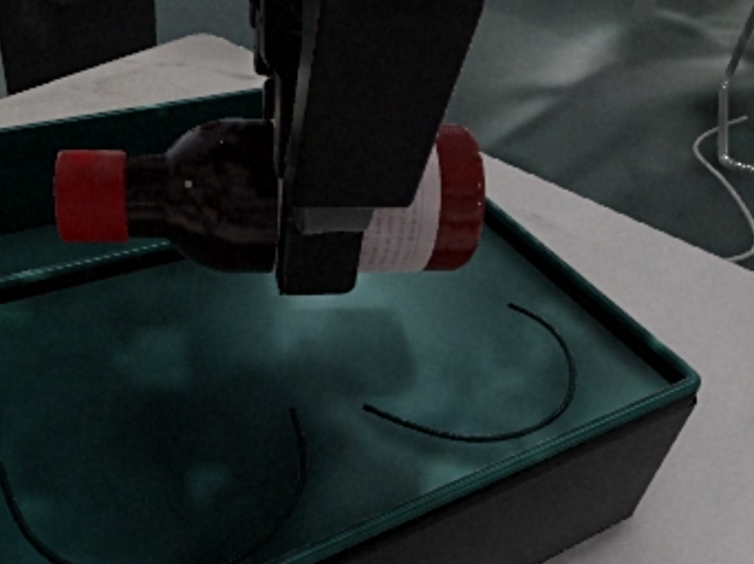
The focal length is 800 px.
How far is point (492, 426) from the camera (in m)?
0.246
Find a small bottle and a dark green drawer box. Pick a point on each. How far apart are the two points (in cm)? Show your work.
Small bottle: at (223, 201), depth ≈ 20.6 cm
Dark green drawer box: at (89, 521), depth ≈ 20.8 cm
Gap across the image ≈ 9.0 cm
Depth gap = 20.8 − 20.6 = 0.2 cm
Total distance = √(gap across the image² + depth gap²) = √(9.0² + 0.2²) = 9.0 cm
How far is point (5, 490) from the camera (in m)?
0.211
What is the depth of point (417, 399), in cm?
25.2
